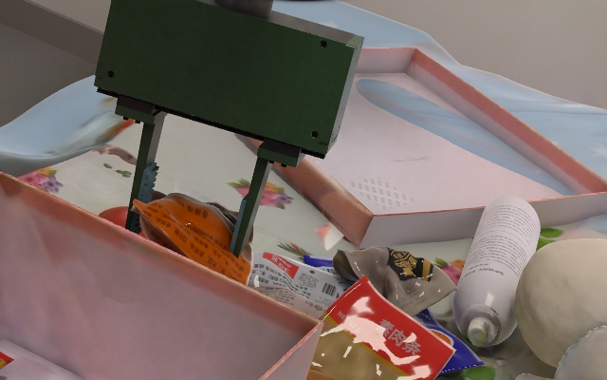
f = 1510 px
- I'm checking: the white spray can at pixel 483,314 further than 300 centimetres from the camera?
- no
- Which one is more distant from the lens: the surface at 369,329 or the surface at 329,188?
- the surface at 329,188
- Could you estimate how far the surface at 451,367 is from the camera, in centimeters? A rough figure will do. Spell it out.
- one hundred seven centimetres
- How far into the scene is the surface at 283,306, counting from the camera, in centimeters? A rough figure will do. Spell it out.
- ninety centimetres
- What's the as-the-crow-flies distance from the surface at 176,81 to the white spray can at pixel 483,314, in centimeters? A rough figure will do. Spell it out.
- thirty-two centimetres
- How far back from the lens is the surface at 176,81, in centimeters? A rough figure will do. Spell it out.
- ninety-four centimetres
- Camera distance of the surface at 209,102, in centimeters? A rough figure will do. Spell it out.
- ninety-four centimetres
